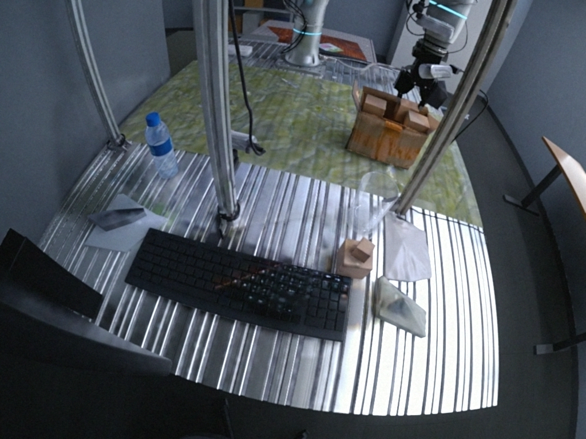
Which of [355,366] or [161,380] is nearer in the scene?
[355,366]

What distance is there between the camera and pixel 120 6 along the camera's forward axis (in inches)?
19.21

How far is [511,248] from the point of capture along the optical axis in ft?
5.235

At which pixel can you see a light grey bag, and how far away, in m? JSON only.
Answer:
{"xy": [402, 238], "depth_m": 0.578}

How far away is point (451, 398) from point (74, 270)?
34.81 inches

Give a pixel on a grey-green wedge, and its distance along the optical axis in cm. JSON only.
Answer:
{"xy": [389, 302], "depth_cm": 47.9}

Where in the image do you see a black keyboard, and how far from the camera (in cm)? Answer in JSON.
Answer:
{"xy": [252, 298], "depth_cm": 46.4}

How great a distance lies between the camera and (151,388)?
0.896 m

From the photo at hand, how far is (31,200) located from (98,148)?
30.0cm

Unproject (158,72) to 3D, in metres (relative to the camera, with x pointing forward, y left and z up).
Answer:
(0.850, 0.546, 0.597)

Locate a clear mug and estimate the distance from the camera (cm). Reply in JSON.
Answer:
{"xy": [381, 188], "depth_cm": 56.1}

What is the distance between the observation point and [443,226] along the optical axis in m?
0.641

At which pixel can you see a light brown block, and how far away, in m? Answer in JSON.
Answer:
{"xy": [400, 112], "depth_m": 0.668}

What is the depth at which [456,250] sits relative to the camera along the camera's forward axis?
23.69 inches

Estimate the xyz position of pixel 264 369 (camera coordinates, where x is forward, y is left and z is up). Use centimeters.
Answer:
(41.1, 5.1, -26.7)

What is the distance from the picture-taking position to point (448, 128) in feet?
1.357

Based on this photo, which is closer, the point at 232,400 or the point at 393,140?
the point at 393,140

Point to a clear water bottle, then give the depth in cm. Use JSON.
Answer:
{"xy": [161, 144], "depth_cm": 52.1}

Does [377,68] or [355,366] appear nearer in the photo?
[355,366]

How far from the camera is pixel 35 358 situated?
7.4 centimetres

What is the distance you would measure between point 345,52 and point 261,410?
2123 mm

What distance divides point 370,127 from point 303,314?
1.672 feet

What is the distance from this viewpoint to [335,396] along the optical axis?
40.3 cm
